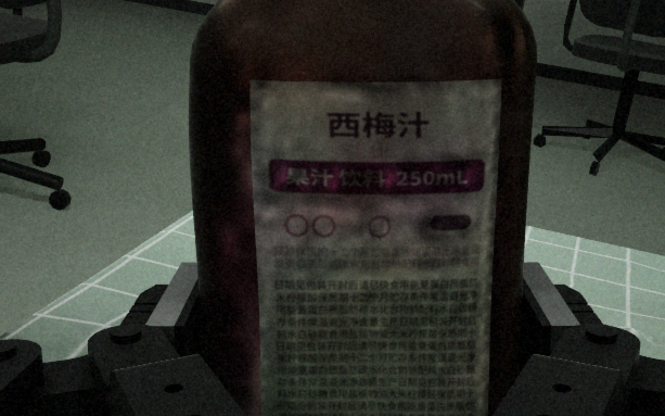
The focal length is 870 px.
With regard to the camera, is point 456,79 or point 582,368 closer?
point 582,368

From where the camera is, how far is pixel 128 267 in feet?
1.783

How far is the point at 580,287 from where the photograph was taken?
0.597m

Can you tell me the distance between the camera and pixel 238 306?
15.5 cm

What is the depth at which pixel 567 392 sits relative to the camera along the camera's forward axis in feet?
0.364

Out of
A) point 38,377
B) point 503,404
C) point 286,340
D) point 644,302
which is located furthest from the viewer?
point 644,302

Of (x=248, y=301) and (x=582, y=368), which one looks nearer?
(x=582, y=368)

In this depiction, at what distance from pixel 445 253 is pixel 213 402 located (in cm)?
5.6

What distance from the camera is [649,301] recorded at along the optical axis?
0.587 metres

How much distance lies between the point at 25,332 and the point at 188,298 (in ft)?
1.061

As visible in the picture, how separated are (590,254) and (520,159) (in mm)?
532

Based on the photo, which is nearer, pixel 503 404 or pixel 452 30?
pixel 503 404

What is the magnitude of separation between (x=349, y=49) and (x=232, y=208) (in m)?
0.034

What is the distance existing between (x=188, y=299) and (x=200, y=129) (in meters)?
0.032

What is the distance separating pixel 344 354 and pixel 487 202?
0.037 metres

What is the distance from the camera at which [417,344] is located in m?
0.155

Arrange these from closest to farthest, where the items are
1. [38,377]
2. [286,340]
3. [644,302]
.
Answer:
[38,377] < [286,340] < [644,302]

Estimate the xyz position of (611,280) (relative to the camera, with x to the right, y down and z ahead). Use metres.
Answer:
(0.198, 0.051, 0.613)

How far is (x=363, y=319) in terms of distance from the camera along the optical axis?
154 millimetres

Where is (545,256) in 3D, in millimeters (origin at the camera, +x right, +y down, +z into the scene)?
(157, 36, 640)

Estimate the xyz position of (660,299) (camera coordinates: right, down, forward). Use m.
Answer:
(0.225, 0.062, 0.593)

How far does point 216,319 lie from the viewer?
0.517ft

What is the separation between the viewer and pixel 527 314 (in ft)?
0.520
